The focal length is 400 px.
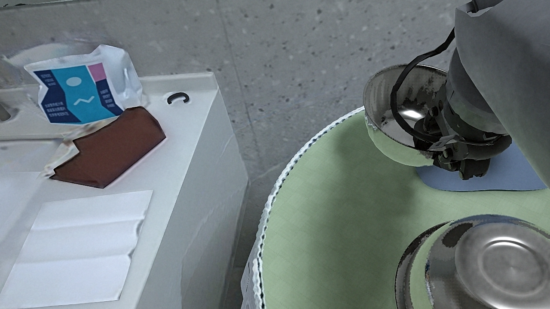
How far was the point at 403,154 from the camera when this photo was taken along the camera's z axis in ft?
1.49

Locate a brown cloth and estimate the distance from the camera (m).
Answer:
(120, 139), 0.864 m

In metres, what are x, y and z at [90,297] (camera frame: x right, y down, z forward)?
(-0.282, 0.219, 0.614)

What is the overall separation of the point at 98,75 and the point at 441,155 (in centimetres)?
76.8

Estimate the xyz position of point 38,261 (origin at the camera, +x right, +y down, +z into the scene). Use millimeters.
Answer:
(-402, 181, 680)

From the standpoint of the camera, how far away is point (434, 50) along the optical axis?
1.204 ft

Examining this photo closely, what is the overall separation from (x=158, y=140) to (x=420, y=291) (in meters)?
0.61

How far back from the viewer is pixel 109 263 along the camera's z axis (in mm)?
651

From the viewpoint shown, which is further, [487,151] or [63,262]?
[63,262]

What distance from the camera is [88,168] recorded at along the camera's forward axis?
826 mm

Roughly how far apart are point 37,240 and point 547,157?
2.586 ft

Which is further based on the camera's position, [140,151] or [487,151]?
[140,151]

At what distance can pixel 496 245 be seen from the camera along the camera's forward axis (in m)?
0.40

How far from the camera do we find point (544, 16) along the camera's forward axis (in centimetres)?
13.1

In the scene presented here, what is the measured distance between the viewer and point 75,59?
0.86 metres

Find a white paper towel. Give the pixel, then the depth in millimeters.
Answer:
(80,230), 712 millimeters

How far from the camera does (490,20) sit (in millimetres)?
166

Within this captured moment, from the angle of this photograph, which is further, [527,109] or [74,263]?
[74,263]

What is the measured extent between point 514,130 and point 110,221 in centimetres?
69.0
